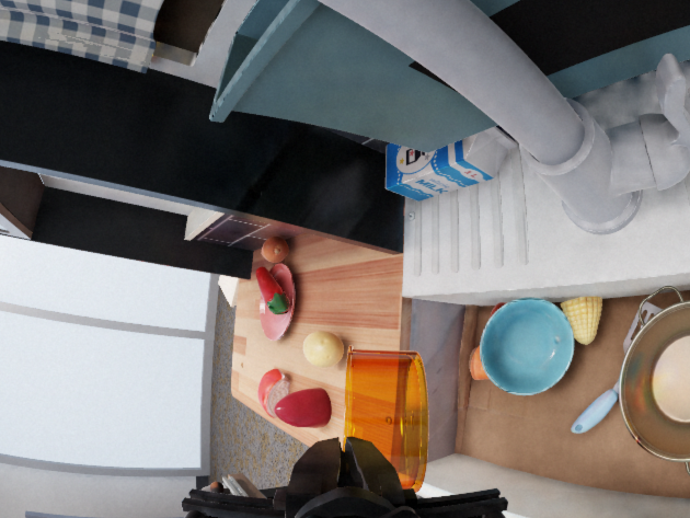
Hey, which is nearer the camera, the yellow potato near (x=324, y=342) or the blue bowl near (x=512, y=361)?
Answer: The blue bowl.
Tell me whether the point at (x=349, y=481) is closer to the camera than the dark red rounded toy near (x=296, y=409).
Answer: Yep.
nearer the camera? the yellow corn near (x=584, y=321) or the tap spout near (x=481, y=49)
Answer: The tap spout, I think.
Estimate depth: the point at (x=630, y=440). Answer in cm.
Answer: Maybe 17.6 cm.
